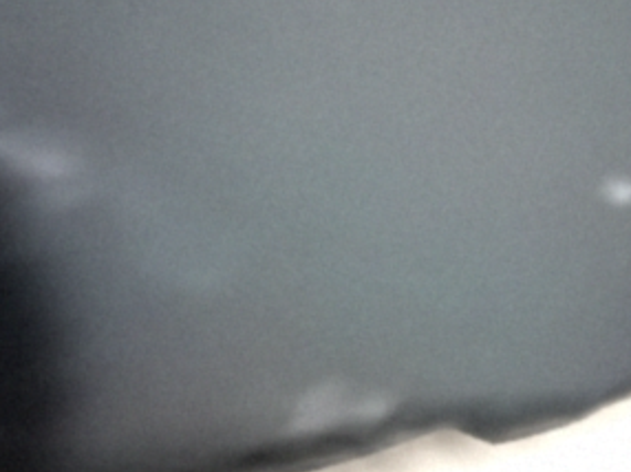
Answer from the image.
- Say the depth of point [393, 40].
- 16.6 centimeters.
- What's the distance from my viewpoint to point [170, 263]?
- 16.6 centimeters.
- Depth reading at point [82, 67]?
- 16.4 centimeters.
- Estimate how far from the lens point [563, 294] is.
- 16.7 centimeters.
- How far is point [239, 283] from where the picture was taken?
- 16.5 centimeters.
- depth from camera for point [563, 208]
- 16.7 centimeters.
